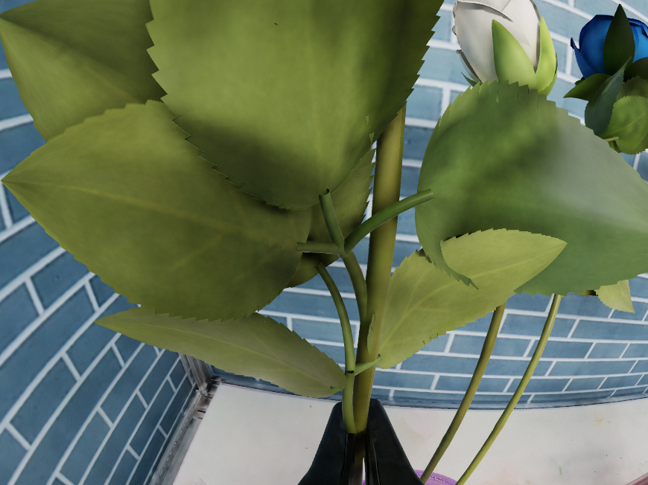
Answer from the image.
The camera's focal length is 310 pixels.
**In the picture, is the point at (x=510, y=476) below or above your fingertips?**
Below

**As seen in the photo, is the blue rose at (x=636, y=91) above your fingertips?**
Yes

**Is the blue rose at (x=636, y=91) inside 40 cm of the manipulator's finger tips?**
Yes

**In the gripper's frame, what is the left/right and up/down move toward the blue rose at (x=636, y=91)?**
13.7 cm right; 12.4 cm up

